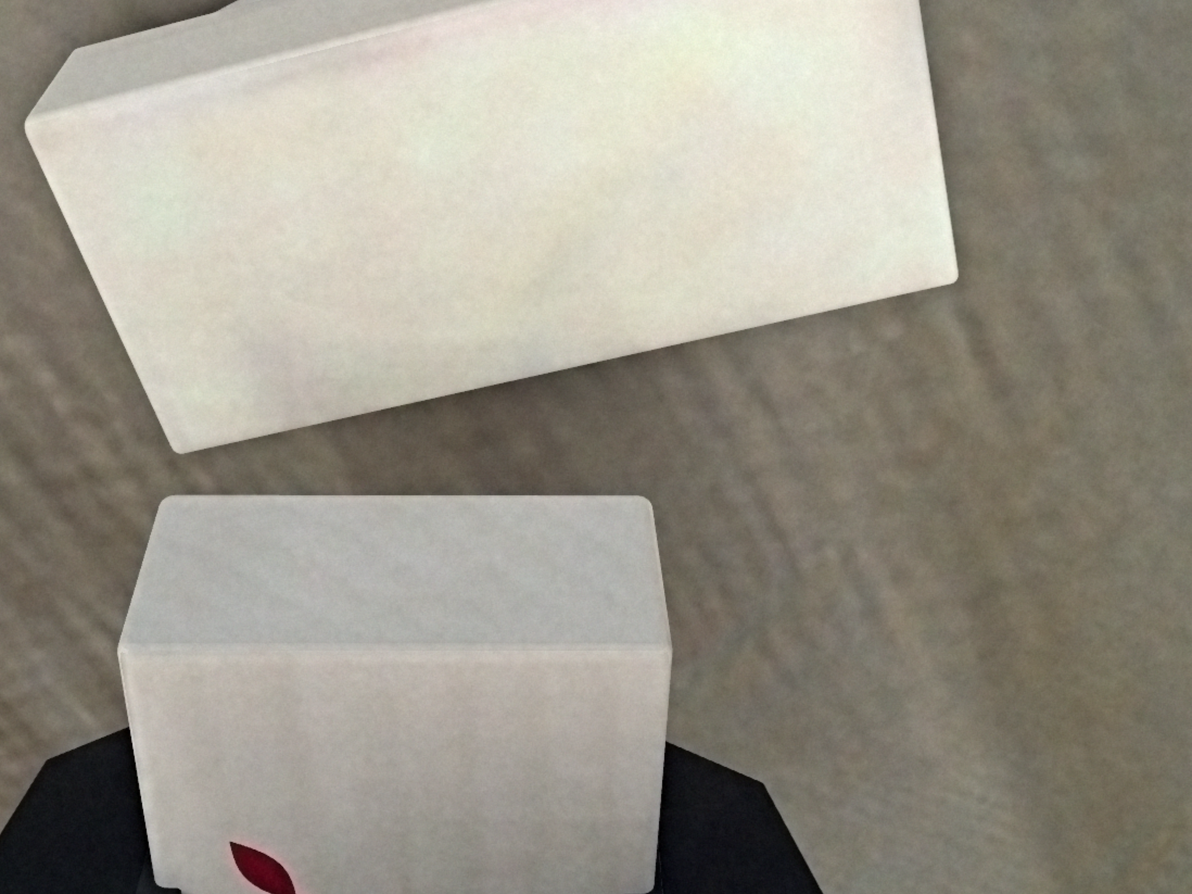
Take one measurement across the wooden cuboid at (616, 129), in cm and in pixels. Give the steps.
Real size ≈ 5.9 cm
Edges: (79, 249), (928, 61)
Apparent size = sqrt((928 - 79)^2 + (249 - 61)^2) = 870 px
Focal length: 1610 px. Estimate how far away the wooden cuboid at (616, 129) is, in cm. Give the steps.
Depth = focal length * real size / apparent size = 1610 * 5.9 / 870 = 10.9 cm
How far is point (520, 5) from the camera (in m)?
0.104
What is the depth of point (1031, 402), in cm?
15.7
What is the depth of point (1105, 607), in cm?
17.0
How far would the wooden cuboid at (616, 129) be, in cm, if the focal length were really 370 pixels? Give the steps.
Depth = focal length * real size / apparent size = 370 * 5.9 / 870 = 2.5 cm
